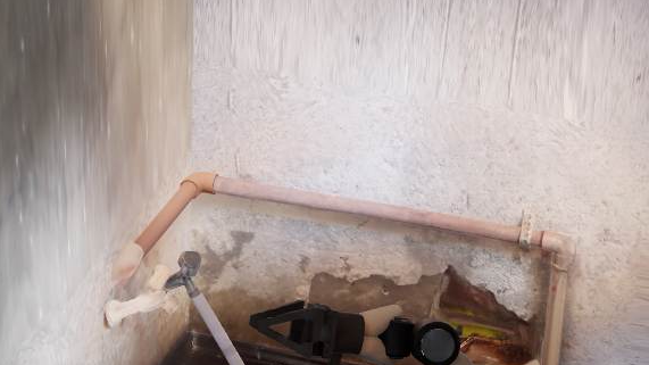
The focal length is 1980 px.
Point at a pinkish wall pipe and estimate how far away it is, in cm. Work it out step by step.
Pixel: (339, 200)
Edge pixels: (213, 183), (520, 235)
Span in the image = sqrt((520 - 213)**2 + (235 - 183)**2) = 311 px
Real span ~ 45.9 cm
Distance from the camera = focal length * real span / span in the image = 1980 * 45.9 / 311 = 292.2 cm
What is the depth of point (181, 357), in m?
3.056
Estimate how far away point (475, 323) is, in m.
3.056
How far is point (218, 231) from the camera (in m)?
3.007
